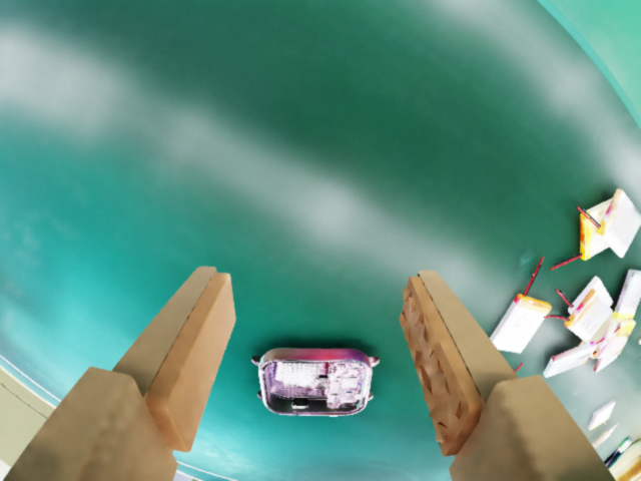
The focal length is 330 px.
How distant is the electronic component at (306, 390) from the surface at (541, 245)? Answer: Around 116 millimetres.
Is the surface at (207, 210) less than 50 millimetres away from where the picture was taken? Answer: No.
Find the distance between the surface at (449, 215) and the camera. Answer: Around 104 millimetres.
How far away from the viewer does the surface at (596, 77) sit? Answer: Around 82 millimetres.
